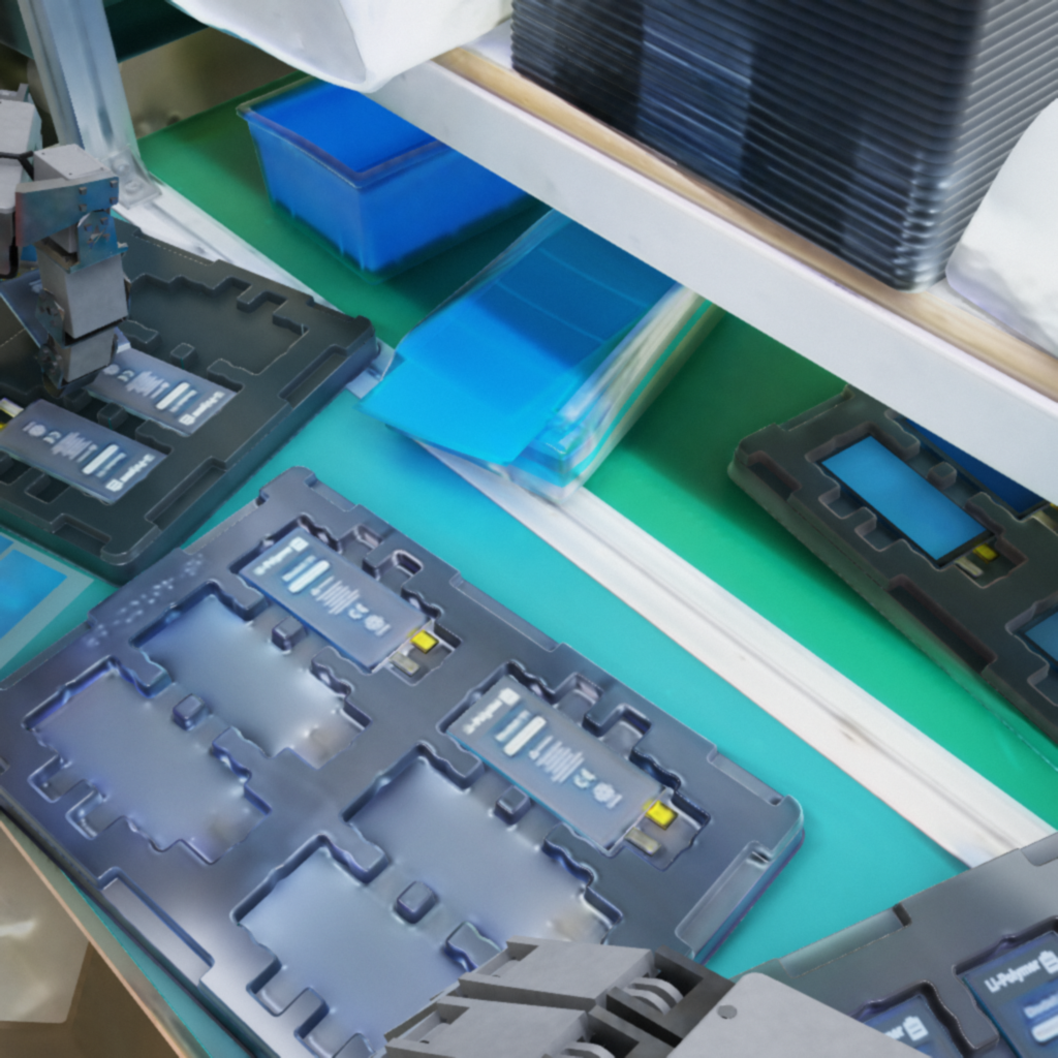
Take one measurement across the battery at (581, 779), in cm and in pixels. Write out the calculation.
True size ≈ 9.7 cm
Endpoints: (476, 701), (638, 822)
Apparent size = √((638 - 476)² + (822 - 701)²) = 202 px
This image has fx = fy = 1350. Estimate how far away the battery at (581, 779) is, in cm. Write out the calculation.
Depth = focal length · true size / apparent size = 1350 · 9.7 / 202 = 64.8 cm
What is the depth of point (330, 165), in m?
0.853
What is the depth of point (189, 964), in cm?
55.6
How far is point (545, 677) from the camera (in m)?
0.648
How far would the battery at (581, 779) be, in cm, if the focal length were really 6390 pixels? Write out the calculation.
Depth = focal length · true size / apparent size = 6390 · 9.7 / 202 = 306.8 cm
